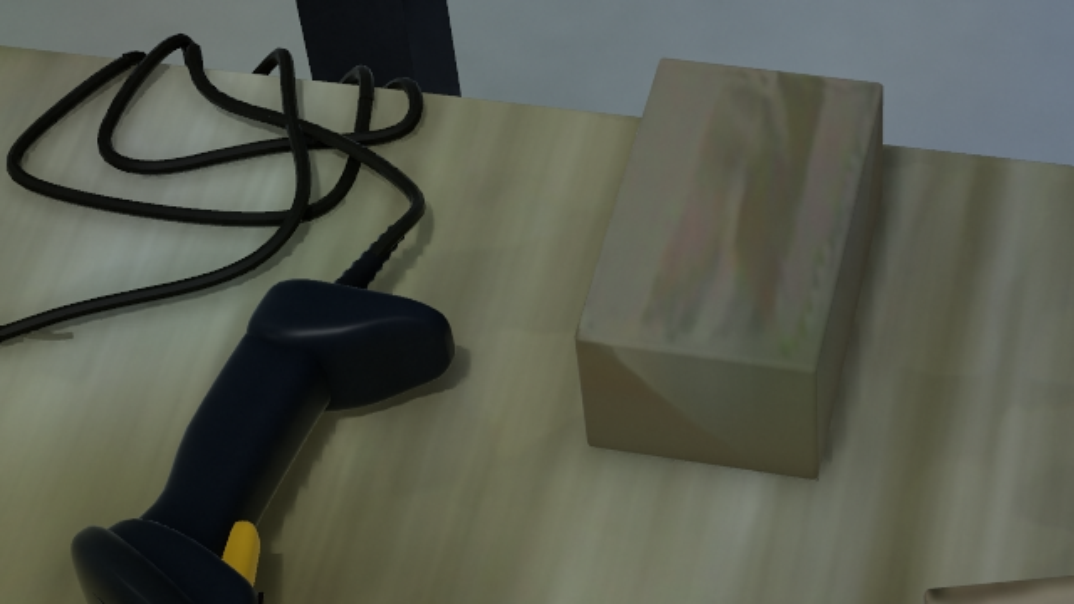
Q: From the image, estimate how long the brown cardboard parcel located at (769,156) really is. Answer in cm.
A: 14.2 cm
